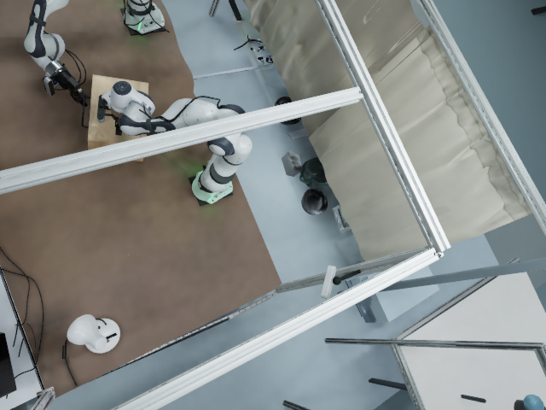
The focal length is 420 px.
Input: Check whether the distance from the camera to the surface at (113, 63) is below 1m.
Output: nope
Input: Answer this for the image: the surface at (355, 91) closer to the camera than the white desk lamp located at (90, 329)?
Output: yep
Input: Is the surface at (31, 397) or the surface at (234, 227) the nearer one?
Output: the surface at (31, 397)
Input: How far off is the surface at (162, 96) from whoever took this picture?
Output: 2.32m
Input: distance from camera to the surface at (206, 237)?
Output: 2.20m
Input: Quick one: depth of the surface at (31, 120)?
Output: 2.04m
